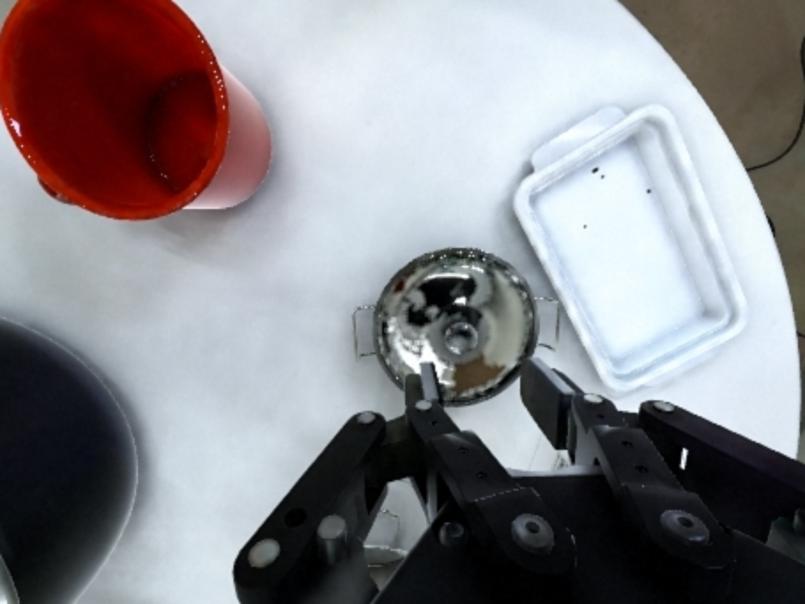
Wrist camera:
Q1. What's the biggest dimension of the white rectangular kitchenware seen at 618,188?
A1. 176 millimeters

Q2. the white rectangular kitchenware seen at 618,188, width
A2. 101 millimeters

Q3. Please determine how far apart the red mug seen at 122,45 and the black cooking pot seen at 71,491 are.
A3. 238 millimeters

